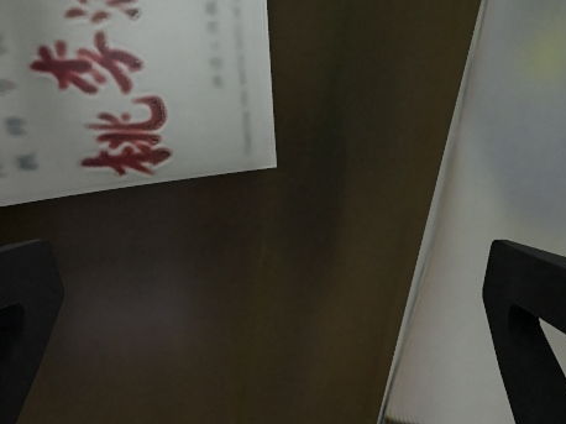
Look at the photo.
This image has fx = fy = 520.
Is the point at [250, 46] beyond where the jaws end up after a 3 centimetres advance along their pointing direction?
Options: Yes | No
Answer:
Yes
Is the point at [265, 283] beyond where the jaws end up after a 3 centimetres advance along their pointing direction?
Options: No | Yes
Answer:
Yes
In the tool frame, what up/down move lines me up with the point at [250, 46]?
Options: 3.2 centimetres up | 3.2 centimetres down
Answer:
3.2 centimetres up
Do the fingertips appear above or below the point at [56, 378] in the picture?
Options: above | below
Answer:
above
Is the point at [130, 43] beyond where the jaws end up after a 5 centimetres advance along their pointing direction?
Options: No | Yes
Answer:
Yes
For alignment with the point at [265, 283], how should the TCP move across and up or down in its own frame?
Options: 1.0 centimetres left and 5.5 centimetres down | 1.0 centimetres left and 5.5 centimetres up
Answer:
1.0 centimetres left and 5.5 centimetres down
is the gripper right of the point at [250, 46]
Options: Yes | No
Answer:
Yes
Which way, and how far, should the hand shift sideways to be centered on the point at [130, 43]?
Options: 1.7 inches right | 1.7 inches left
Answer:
1.7 inches left
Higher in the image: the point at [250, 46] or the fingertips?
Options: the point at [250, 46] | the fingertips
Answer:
the point at [250, 46]
